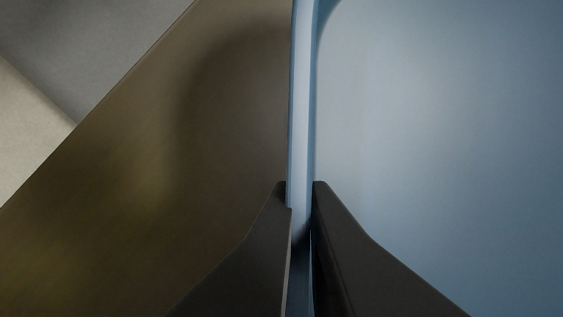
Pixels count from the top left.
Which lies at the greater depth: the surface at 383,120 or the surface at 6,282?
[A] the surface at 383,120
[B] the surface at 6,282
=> [B]
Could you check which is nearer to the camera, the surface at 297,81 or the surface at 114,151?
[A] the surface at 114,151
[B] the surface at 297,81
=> [B]
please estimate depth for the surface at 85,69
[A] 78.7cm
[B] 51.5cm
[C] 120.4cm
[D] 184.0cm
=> [A]
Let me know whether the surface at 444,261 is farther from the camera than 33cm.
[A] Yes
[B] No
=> [B]
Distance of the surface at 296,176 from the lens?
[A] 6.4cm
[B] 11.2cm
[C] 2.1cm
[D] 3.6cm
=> [B]
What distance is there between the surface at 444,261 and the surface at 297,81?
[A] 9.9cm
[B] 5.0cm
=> [A]
